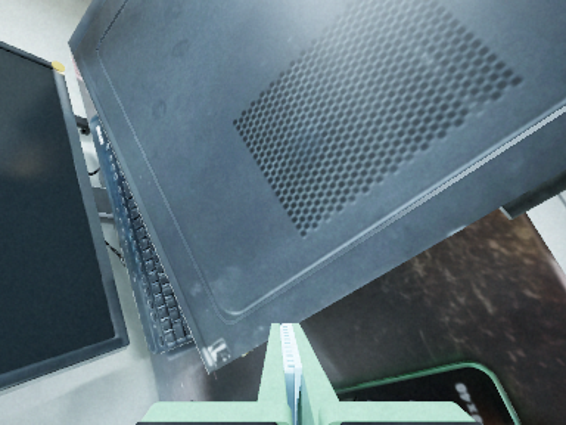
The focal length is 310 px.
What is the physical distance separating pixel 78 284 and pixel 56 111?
0.987ft

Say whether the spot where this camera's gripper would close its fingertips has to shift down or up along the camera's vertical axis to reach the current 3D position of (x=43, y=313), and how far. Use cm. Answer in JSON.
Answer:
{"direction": "down", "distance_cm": 6.2}

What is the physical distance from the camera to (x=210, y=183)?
262 mm

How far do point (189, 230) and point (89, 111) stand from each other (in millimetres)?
556

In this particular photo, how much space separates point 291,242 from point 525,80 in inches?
6.35

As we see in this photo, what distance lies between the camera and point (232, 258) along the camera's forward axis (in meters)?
0.249

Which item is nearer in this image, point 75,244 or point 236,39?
point 236,39

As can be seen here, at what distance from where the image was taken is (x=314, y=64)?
22.1 cm

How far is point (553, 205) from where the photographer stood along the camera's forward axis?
882 mm

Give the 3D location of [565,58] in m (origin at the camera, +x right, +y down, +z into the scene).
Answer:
(0.139, -0.076, 0.159)

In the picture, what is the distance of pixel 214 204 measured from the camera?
10.21 inches

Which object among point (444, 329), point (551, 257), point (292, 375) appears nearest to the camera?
point (292, 375)

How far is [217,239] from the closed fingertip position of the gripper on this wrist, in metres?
0.141

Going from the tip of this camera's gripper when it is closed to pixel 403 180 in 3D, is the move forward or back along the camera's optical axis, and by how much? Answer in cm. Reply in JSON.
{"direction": "forward", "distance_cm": 5.9}

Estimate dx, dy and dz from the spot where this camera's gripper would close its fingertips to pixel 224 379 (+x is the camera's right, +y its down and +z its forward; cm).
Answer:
(-8.9, 19.0, 32.5)

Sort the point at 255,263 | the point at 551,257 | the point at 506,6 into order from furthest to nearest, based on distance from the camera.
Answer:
the point at 551,257 > the point at 255,263 > the point at 506,6

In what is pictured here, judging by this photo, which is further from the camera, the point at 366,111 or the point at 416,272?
the point at 416,272

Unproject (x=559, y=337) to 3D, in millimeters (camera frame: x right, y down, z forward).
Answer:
(247, 112, 288)

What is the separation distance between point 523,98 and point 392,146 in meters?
0.067

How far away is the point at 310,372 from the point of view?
0.085 metres

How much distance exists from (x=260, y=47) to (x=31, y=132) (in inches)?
16.47

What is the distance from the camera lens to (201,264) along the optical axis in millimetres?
264

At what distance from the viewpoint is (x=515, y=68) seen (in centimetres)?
16.8

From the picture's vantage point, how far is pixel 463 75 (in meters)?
0.178

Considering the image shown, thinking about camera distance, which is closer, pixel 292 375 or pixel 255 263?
pixel 292 375

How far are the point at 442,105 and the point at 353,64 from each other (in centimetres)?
6.4

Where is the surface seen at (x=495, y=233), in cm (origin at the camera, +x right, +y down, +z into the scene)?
(20.8, 2.1, 31.2)
